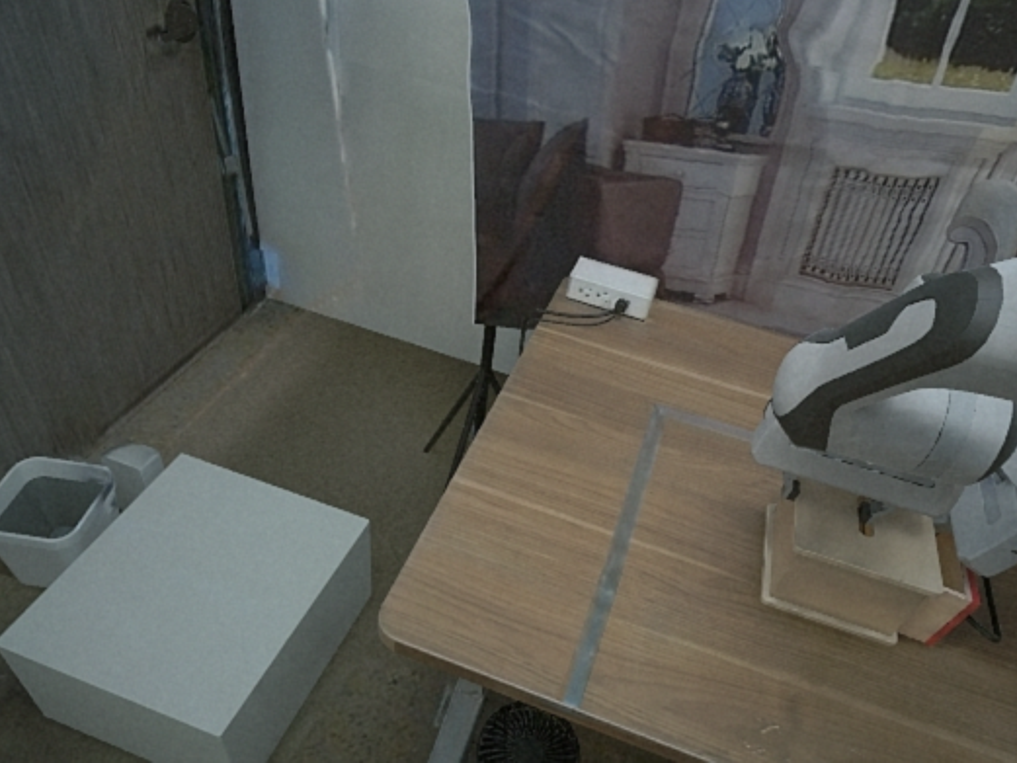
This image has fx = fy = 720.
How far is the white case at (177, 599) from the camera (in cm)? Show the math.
Actual span ≈ 52.3 cm
Edges: (90, 544), (314, 685)
Span in pixels = √((314 - 90)² + (685 - 544)²) = 265 px
Depth = focal length × actual span / span in pixels = 720 × 52.3 / 265 = 142.1 cm
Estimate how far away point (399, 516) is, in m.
1.91
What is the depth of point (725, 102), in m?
1.03
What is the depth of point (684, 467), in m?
0.96
